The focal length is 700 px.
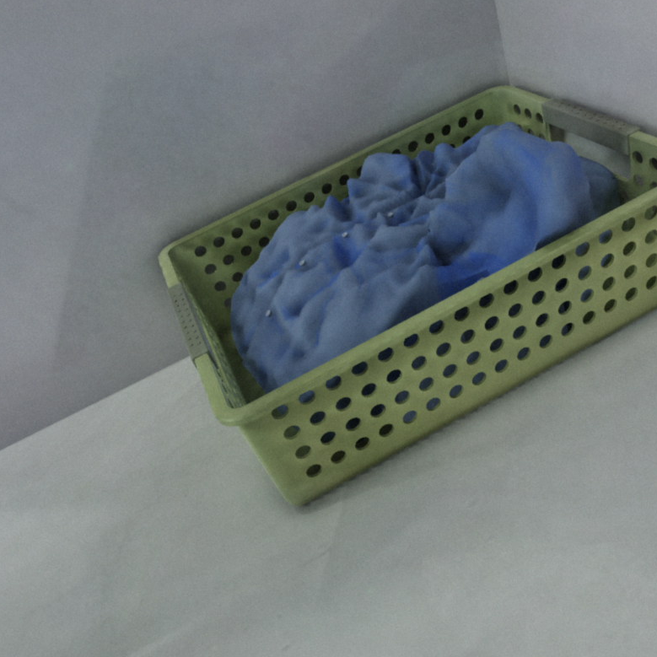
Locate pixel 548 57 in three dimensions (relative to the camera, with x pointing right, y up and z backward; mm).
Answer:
(148, 182, -456)

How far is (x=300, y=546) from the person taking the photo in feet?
1.16

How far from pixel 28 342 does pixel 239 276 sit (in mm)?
154

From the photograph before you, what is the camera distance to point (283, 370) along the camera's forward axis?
1.243ft

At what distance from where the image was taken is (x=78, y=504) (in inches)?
17.02

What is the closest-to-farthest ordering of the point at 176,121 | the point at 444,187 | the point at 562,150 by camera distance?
the point at 562,150
the point at 444,187
the point at 176,121

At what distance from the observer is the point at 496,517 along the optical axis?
32.8 cm

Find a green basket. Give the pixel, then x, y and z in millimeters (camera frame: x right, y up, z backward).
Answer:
(616, 288), at (157, 22, -372)

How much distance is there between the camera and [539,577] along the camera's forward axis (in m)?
0.30

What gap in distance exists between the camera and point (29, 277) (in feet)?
1.55

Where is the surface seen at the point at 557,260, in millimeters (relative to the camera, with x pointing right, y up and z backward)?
(117, 35, -351)

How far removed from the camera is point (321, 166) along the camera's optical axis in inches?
19.82

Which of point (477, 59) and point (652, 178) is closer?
point (652, 178)

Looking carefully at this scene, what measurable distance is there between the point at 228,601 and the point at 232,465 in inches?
3.43

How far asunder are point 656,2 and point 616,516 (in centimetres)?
25.7

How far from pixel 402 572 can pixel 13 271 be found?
31.9cm

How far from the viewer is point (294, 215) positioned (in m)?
0.46

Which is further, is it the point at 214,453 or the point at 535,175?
the point at 214,453
